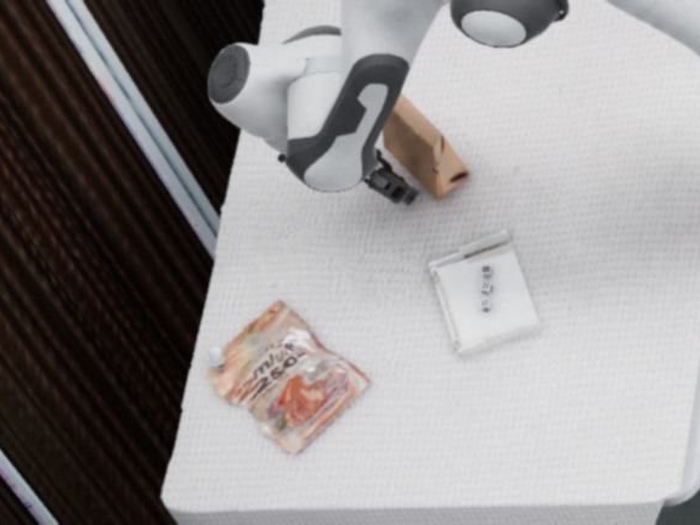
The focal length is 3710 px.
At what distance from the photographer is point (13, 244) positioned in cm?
441.0

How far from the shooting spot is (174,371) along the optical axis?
188.99 inches

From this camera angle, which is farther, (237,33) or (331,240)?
(237,33)

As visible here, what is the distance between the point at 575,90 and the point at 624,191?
169 mm

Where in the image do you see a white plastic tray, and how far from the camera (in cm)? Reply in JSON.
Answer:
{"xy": [507, 319], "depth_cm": 420.4}

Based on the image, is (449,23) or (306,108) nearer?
(306,108)

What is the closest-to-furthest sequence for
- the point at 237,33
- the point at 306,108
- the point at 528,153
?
the point at 306,108
the point at 528,153
the point at 237,33

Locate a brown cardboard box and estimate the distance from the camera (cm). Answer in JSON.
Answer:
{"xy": [424, 150], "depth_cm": 428.8}

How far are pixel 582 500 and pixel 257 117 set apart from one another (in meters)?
0.556

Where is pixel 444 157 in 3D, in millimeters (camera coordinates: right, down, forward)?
(109, -122, 4293)

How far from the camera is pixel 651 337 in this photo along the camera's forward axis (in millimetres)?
4129

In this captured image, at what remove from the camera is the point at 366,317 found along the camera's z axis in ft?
14.035

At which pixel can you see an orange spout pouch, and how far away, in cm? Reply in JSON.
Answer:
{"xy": [275, 388], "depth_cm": 424.7}

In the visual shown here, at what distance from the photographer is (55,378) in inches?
177.66

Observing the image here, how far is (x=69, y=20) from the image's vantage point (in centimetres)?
449.9

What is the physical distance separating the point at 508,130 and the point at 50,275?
0.590m

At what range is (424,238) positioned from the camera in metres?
4.314

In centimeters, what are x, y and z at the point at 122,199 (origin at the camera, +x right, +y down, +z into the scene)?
(-28.6, -7.8, 465.2)

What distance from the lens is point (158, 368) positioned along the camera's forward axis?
4.759m

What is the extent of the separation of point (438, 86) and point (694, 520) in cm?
73.1
